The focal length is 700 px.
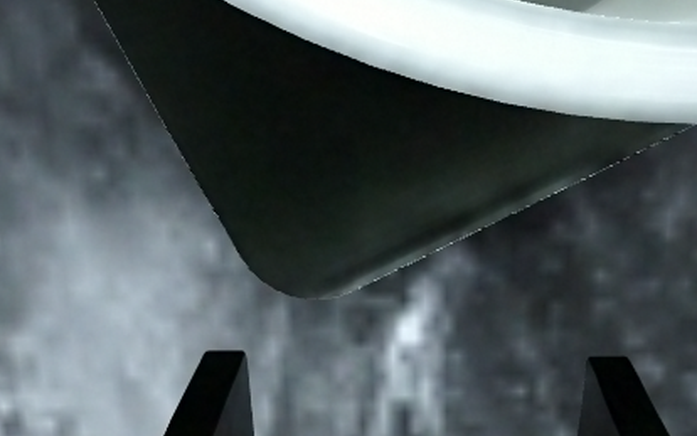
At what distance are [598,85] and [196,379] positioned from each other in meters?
0.10

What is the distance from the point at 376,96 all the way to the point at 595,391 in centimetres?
6.2

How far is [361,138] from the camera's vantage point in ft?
0.40

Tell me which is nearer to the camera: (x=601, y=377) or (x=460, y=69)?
(x=460, y=69)

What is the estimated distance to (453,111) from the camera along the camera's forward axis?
121 mm

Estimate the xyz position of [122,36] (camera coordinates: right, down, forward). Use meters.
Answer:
(-0.037, -0.030, 0.120)

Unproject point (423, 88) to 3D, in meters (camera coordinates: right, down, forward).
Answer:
(0.013, -0.022, 0.120)

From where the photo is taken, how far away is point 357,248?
4.98 inches

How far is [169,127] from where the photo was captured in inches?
4.86

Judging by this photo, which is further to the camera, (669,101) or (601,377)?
(601,377)

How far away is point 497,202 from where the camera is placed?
0.12 meters

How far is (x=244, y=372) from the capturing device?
0.402 ft

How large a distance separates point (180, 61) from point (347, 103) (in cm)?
2.9

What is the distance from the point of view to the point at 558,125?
4.74 inches

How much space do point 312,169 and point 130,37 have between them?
3.7 centimetres

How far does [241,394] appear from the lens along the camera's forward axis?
120 millimetres

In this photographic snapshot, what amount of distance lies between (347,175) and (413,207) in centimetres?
1.3

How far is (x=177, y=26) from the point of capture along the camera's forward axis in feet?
0.39

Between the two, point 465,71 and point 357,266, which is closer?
point 465,71

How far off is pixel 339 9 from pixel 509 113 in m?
0.10

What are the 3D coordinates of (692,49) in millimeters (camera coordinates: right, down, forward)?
(12, -6, 25)
